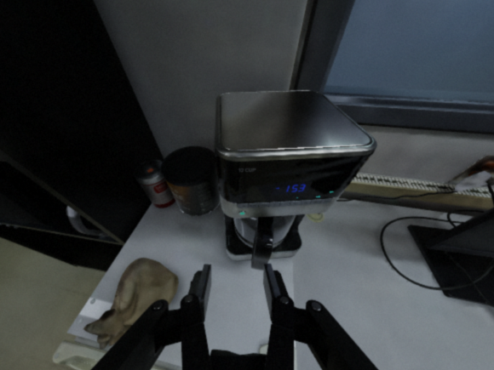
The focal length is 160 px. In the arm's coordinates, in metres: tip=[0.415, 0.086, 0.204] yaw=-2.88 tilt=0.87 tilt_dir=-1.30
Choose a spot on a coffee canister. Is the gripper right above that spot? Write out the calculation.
Coffee canister: pixel (206, 198)
Going straight down, the gripper lands at: (237, 305)
Offset right in the picture ~ -0.093 m
Offset up in the picture ~ 0.249 m
Picture right, in the arm's axes = (cos(yaw), sin(yaw)) = (cos(-2.88), sin(-2.88)) = (-0.966, -0.259)
Picture up, in the arm's axes = (-sin(yaw), cos(yaw)) = (0.259, -0.966)
Move = offset right * picture right + offset up * picture up = -0.093 * (-0.966, -0.259) + 0.249 * (0.259, -0.966) = (0.154, -0.216) m
Goal = tip + move = (0.415, 0.086) + (0.154, -0.216) = (0.569, -0.130) m
Distance to move = sqrt(0.154**2 + (-0.216)**2) = 0.265 m
Lined up (within 0.02 m)? 0.265 >= 0.02, so no
